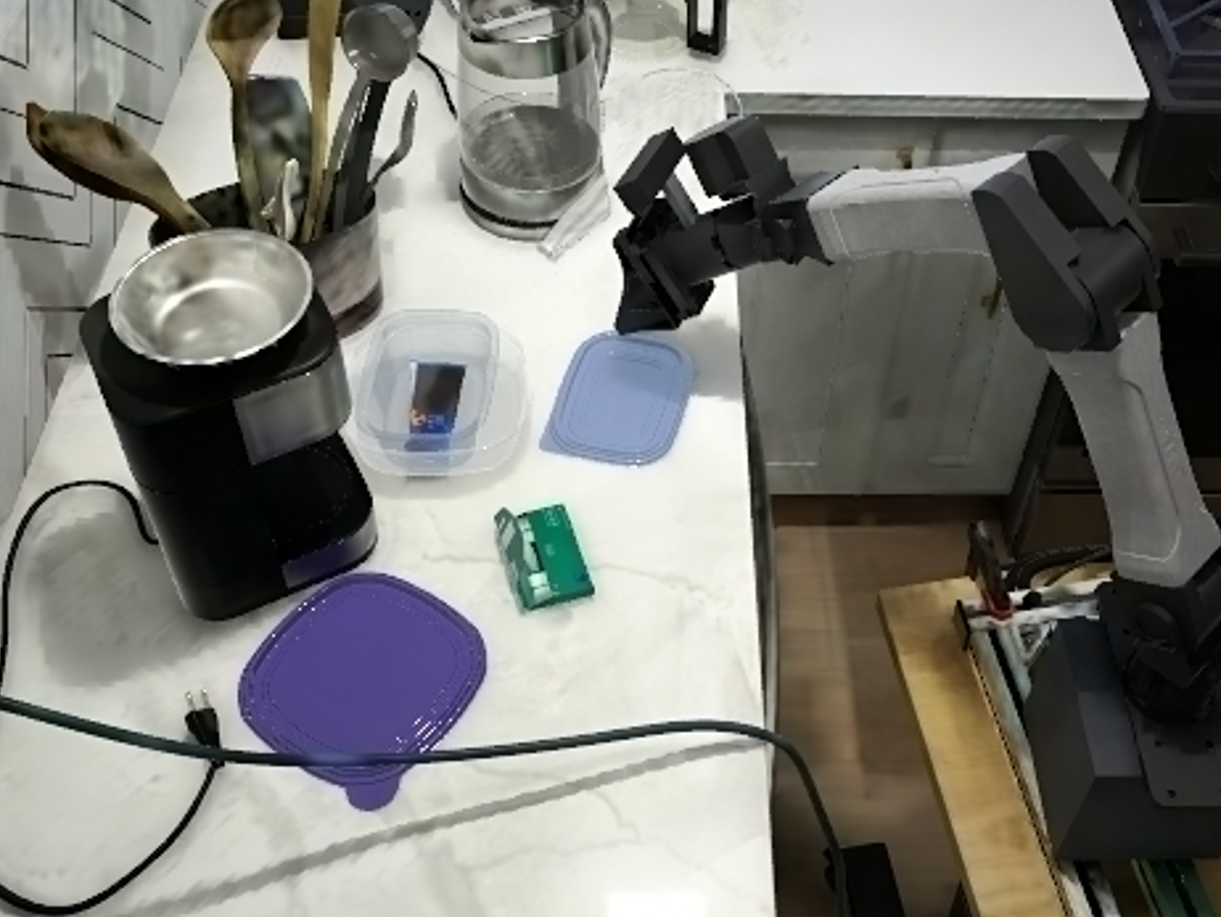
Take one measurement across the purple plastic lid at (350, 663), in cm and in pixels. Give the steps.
Real span: about 18.6 cm
Edges: (245, 663), (486, 663)
Apparent span = 486 - 245 = 241 px
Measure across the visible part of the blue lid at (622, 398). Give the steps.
Real span: about 11.8 cm
Edges: (560, 386), (684, 411)
Apparent span = sqrt((684 - 560)^2 + (411 - 386)^2) = 126 px
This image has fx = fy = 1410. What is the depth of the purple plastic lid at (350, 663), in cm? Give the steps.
Distance = focal length * real span / apparent span = 1410 * 18.6 / 241 = 108.8 cm
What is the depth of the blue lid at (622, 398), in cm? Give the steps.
Distance = focal length * real span / apparent span = 1410 * 11.8 / 126 = 132.0 cm
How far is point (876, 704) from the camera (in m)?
2.134
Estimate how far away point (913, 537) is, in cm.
235.3
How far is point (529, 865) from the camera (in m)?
1.008
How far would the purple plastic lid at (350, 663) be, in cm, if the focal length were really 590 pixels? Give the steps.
Distance = focal length * real span / apparent span = 590 * 18.6 / 241 = 45.5 cm
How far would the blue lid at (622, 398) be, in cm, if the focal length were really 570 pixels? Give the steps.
Distance = focal length * real span / apparent span = 570 * 11.8 / 126 = 53.4 cm
